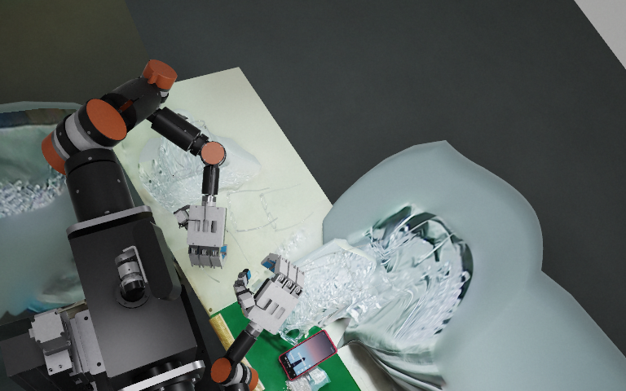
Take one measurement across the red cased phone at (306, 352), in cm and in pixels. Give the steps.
Actual size ≈ 7.8 cm
Opposite edges: (300, 343), (315, 366)
Apparent size = √((315 - 300)² + (366 - 343)²) = 27 px
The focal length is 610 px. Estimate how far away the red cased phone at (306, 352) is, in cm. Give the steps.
Distance = focal length · actual size / apparent size = 610 · 7.8 / 27 = 176.2 cm
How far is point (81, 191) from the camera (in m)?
1.40
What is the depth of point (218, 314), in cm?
183.3
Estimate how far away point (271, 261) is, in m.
1.71
